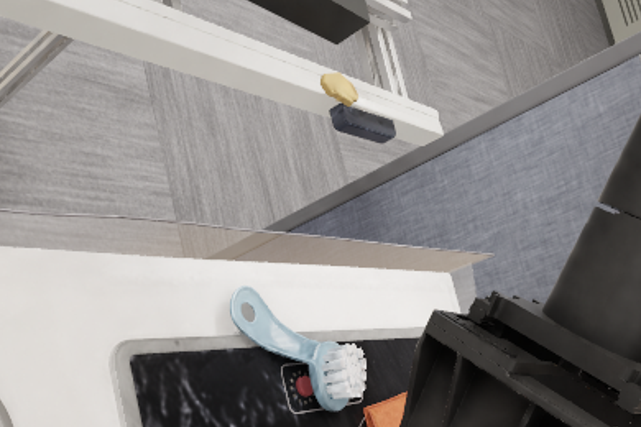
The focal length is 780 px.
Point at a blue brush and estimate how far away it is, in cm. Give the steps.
Pixel: (341, 376)
Opposite edges: (241, 285), (361, 395)
Span in pixels = √((361 − 241)² + (395 − 285)²) = 163 px
Physical span ≈ 9.4 cm
Distance from the camera = focal length × physical span / span in pixels = 780 × 9.4 / 163 = 45.0 cm
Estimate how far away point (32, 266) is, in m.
0.34
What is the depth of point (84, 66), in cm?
122.5
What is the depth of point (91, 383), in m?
0.35
